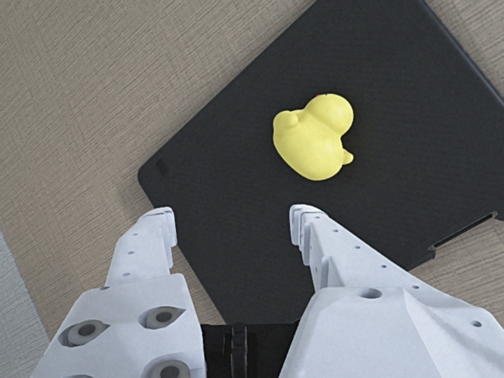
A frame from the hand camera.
How far is it from the fingertips to point 327,31 in mm?
82 mm
how much sideways and how much vertical for the gripper to target point 414,14
(Unit: mm)
60 mm right / 60 mm up
Camera view: the yellow duck at 320,139 left or right of the gripper?
right
Please find the distance between point 317,186 and the gripper's fingertips. (Unit: mm)
48 mm
Does the TCP fall short of point 414,14 after 70 mm along its heading?
no
